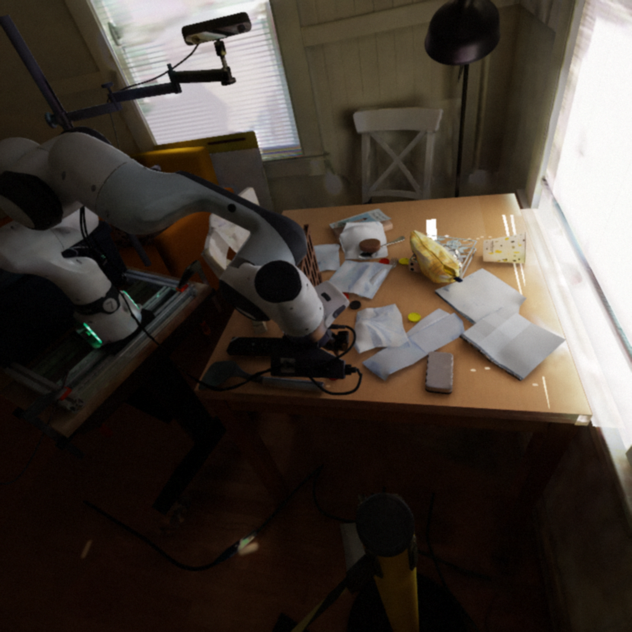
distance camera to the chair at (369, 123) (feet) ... 6.0
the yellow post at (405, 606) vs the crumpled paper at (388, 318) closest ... yellow post
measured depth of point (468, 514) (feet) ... 4.3
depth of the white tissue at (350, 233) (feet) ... 4.2
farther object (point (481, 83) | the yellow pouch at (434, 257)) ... point (481, 83)
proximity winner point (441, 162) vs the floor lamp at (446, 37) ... floor lamp at (446, 37)
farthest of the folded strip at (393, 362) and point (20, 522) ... point (20, 522)
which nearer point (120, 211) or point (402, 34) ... point (120, 211)
